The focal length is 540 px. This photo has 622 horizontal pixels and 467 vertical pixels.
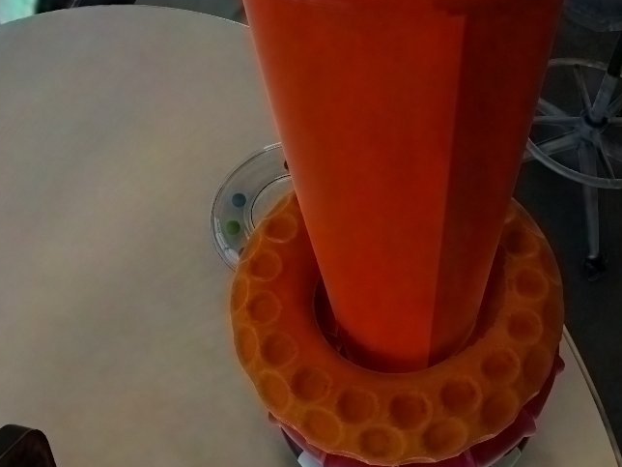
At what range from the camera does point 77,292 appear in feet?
0.88

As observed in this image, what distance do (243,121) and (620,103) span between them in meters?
1.59

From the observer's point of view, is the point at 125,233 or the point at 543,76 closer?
the point at 543,76

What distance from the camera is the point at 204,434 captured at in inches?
8.60

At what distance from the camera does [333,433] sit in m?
0.12

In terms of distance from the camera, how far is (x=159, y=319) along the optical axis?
252 mm

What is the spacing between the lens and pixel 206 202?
28.5cm

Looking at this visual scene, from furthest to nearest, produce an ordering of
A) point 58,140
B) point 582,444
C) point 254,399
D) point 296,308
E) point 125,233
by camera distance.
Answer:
point 58,140 > point 125,233 > point 254,399 > point 582,444 > point 296,308

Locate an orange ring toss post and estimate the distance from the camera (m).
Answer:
(412, 76), 0.050 m

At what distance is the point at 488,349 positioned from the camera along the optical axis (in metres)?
0.12

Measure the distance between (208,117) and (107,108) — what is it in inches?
3.19

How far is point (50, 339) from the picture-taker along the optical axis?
25.6 cm

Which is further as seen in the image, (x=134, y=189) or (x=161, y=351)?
(x=134, y=189)

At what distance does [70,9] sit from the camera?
0.44 m

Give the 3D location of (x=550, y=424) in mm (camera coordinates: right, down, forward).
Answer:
(96, 80, 195)

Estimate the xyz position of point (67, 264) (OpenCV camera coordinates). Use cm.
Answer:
(-13.7, 1.6, 27.9)

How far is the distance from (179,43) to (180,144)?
0.10 m

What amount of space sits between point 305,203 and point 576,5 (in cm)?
98.6
